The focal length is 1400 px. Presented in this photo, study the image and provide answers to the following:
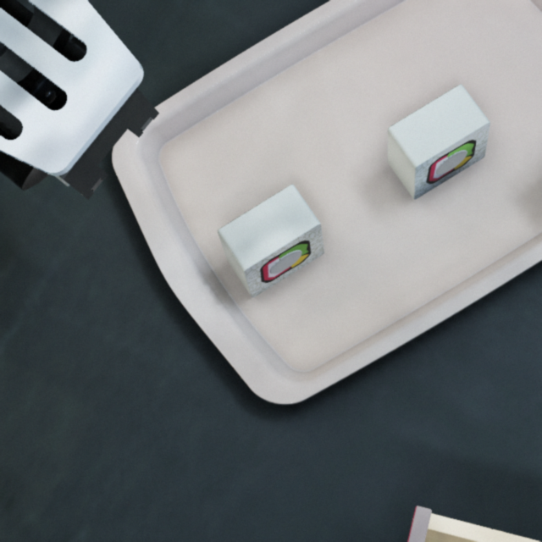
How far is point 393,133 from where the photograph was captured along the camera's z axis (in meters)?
0.580

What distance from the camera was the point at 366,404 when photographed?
58.5 centimetres

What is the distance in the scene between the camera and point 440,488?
1.876 feet

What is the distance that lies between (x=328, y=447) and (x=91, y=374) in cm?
10.6

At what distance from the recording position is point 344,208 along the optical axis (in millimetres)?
611

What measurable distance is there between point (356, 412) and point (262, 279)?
0.068 metres

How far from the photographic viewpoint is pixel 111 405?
0.594m

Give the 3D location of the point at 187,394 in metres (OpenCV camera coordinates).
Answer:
(-0.035, 0.052, 0.593)

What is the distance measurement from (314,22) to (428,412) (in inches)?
7.20

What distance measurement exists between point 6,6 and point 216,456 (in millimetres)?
225

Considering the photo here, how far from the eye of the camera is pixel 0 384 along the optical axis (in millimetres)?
601

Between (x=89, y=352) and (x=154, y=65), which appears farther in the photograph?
(x=154, y=65)

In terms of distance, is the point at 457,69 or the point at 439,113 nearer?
the point at 439,113

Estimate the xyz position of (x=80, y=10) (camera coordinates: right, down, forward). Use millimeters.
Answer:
(-57, -77, 414)

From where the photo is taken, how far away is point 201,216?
61.5 cm

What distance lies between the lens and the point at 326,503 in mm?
574
